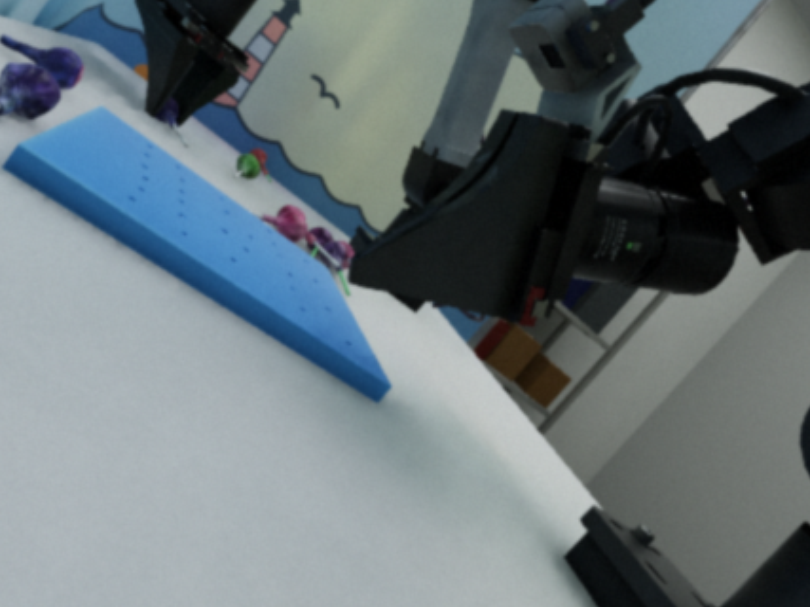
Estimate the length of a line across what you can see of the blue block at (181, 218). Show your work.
Actual size: about 19.3 cm
Edges: (43, 132), (362, 331)
Size in pixels = sqrt((362 - 43)^2 + (331 - 132)^2) = 376 px
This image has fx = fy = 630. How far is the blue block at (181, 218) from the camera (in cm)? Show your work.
Distance = focal length * actual size / size in pixels = 630 * 19.3 / 376 = 32.3 cm
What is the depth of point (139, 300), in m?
0.224
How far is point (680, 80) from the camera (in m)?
0.321
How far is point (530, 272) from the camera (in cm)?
30.8
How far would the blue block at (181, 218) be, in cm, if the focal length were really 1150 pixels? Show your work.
Distance = focal length * actual size / size in pixels = 1150 * 19.3 / 376 = 59.0 cm
